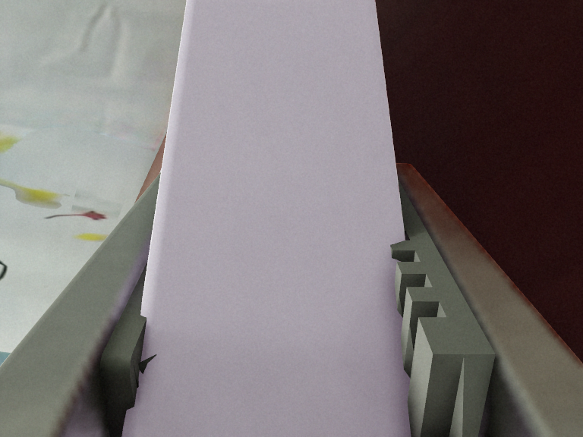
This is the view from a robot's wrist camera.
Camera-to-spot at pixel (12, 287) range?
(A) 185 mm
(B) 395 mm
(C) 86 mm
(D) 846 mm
D

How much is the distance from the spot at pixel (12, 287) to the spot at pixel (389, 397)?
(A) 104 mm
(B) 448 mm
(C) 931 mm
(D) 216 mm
C

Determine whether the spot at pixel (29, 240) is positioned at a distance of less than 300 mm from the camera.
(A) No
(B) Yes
A

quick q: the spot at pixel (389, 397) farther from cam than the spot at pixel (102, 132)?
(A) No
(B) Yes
A

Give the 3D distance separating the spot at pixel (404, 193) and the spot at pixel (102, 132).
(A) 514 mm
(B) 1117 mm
A

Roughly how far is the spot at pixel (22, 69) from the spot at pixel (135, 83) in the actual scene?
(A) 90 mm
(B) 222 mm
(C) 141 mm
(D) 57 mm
A

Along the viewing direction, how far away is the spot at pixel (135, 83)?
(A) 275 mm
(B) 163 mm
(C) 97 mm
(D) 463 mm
D

